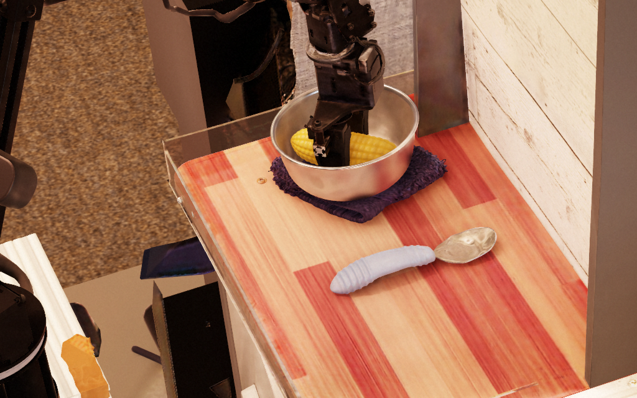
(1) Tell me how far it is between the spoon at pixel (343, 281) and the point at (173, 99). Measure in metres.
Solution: 0.57
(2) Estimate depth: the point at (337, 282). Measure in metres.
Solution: 1.88
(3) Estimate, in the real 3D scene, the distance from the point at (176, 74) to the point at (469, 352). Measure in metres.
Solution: 0.63
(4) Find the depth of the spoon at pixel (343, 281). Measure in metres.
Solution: 1.87
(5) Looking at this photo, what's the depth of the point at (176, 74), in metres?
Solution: 2.34
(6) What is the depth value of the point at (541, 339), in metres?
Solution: 1.82
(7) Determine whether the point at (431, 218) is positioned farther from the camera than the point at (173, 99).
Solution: no
